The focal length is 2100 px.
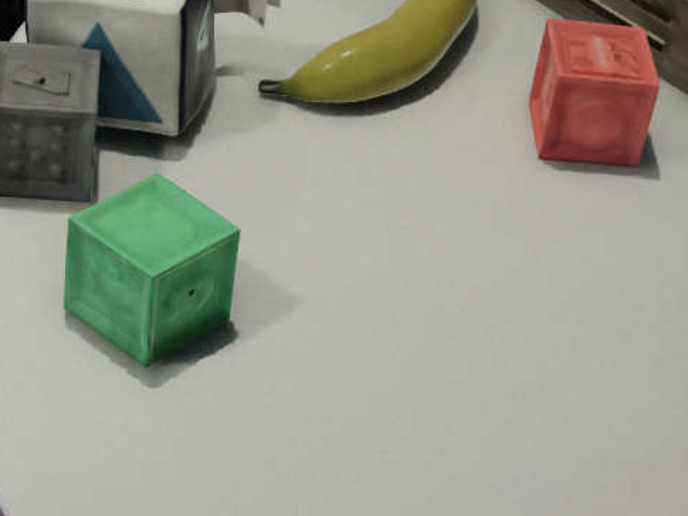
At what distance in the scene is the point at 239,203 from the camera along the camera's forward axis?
3.382 feet

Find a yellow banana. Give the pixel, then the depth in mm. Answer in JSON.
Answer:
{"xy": [349, 73], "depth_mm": 1088}

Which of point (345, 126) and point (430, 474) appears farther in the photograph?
point (345, 126)

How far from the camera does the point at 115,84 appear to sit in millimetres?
1034

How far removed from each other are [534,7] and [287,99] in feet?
0.61

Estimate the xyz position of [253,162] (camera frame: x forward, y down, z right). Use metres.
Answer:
(1.059, -0.048, -0.046)

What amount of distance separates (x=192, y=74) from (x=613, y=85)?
8.39 inches

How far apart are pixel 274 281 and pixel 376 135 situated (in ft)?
0.45

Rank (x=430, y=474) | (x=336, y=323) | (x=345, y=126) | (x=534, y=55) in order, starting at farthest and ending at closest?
(x=534, y=55) → (x=345, y=126) → (x=336, y=323) → (x=430, y=474)

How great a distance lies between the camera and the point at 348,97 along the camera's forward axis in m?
1.09

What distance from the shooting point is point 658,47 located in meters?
1.17

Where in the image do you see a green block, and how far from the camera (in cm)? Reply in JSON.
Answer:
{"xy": [121, 270], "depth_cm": 91.4}

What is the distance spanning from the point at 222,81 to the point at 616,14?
246 mm

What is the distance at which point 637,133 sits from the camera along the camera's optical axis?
1.08m

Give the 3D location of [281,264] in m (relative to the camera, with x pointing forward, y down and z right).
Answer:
(0.998, 0.003, -0.030)

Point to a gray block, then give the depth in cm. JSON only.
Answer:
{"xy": [23, 82], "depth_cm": 99.8}

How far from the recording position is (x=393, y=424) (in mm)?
921

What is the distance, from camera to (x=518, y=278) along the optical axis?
1.01m

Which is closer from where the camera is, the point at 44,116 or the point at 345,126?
the point at 44,116

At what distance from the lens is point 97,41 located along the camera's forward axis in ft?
3.35
